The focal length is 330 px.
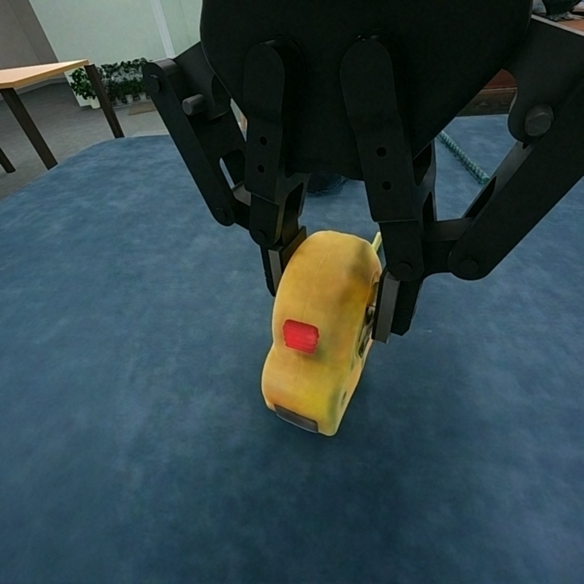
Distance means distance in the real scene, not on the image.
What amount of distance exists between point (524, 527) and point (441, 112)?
158 millimetres

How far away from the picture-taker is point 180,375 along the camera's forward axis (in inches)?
8.09

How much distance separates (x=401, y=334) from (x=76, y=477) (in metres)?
0.17

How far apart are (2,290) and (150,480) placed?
0.25 m

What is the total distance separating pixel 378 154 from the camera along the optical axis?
8.6 centimetres

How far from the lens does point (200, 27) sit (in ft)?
0.31

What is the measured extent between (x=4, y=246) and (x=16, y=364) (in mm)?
198

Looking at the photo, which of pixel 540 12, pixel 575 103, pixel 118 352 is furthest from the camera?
pixel 540 12

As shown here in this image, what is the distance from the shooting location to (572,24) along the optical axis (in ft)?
3.11

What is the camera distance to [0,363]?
230mm

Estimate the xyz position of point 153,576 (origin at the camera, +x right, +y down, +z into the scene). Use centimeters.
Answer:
(-5.6, 11.5, 13.4)

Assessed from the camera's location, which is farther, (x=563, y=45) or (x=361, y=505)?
(x=361, y=505)

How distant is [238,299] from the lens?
0.825 feet

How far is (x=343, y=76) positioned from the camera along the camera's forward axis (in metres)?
0.08

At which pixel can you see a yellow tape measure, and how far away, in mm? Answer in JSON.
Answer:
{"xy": [347, 267], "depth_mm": 123}

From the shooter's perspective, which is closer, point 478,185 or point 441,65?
point 441,65

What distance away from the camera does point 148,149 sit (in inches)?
21.47

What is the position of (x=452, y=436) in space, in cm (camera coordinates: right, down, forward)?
(7.8, 7.0, 16.2)
